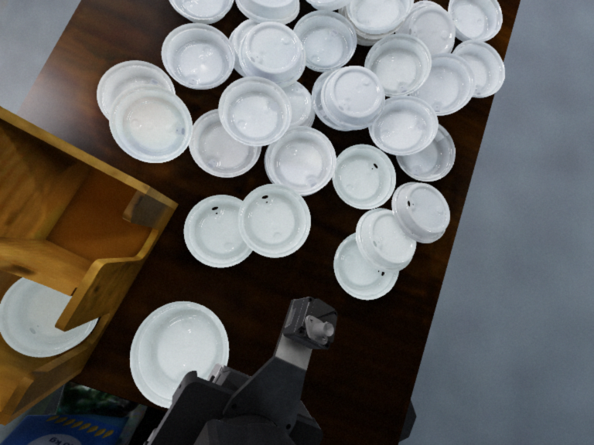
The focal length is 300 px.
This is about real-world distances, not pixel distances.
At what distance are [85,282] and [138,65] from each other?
0.921 feet

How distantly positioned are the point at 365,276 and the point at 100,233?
0.341 metres

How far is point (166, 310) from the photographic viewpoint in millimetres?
280

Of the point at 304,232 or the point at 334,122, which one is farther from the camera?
the point at 334,122

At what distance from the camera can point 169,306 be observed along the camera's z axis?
0.926 ft

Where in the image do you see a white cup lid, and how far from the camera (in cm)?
(213, 236), 38.0 cm

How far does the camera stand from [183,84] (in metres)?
0.377

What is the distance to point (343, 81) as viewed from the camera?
39.4 centimetres

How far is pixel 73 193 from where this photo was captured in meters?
0.355

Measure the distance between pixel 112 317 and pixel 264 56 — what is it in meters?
0.376

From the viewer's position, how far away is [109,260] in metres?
0.280

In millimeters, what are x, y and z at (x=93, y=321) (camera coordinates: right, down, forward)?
(-224, 109, 325)

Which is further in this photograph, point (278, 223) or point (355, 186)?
point (355, 186)

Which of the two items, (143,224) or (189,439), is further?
(143,224)

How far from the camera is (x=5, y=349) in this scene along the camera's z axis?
308 millimetres

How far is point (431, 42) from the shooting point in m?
0.432

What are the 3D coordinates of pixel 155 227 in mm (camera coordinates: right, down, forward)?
(-164, 6, 343)

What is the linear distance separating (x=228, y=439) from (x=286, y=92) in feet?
1.254
